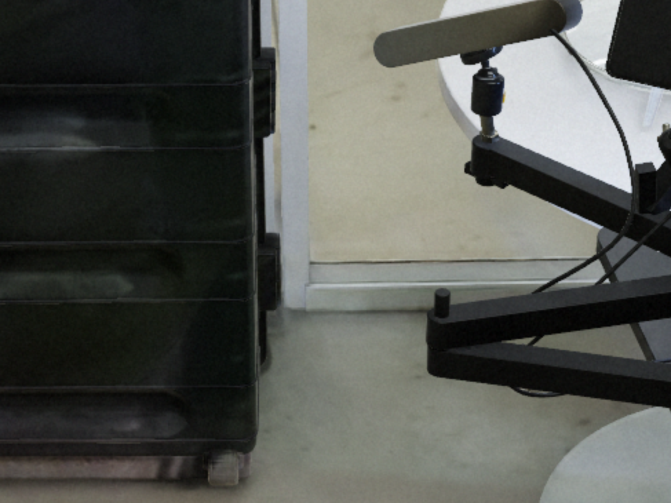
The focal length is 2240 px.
Operator: From where this photo was taken, how far away is the surface at (102, 258) in m?
Robot: 2.87 m
Operator: Compute the norm of the vector from the surface at (102, 258) to the surface at (651, 139). I need it in m.
Robot: 0.82 m
Operator: Tell me how far into the scene the surface at (225, 109) sits, measured from the camera. I need it in m.
Robot: 2.74 m
Operator: Kindly provide the distance between the surface at (75, 303) and the surface at (558, 452). I need it in m.
Robot: 0.71 m
Operator: Does the surface at (62, 423) lie beyond 7.3 m of the camera? Write 1 for yes and 0 for no.
Robot: 0
Operator: How much distance separates the camera from the surface at (75, 303) in m?
Robot: 2.88 m
Operator: Does the surface at (515, 40) lie beyond 1 m of the camera? Write 1 for yes and 0 for no.
Robot: 1
Operator: Say the depth of the surface at (558, 452). I need it in m.
Robot: 3.10 m
